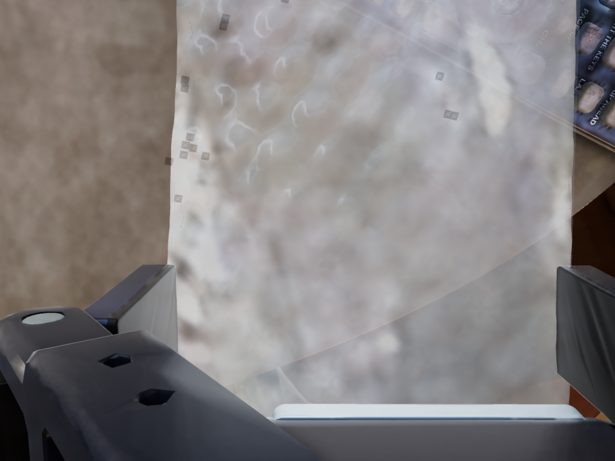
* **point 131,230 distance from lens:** 22 centimetres
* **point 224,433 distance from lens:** 4 centimetres
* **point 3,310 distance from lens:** 24 centimetres
